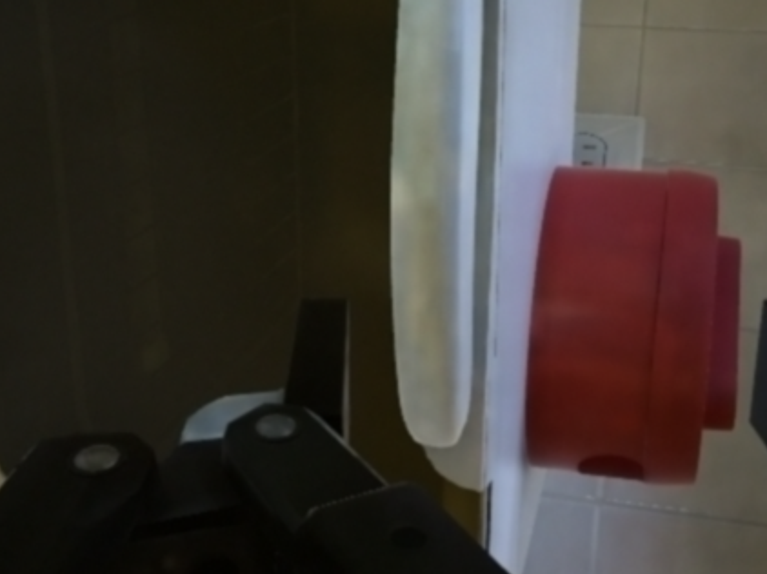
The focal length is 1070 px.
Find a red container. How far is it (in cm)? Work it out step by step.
Location: (646, 249)
Opposite edges: (628, 479), (638, 170)
Apparent span = √((638 − 628)² + (479 − 170)²) = 309 px
Physical span ≈ 11.2 cm
Distance = focal length × physical span ÷ apparent span = 1070 × 11.2 ÷ 309 = 38.8 cm
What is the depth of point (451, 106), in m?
0.238
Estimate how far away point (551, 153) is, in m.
0.396
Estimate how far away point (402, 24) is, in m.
0.240
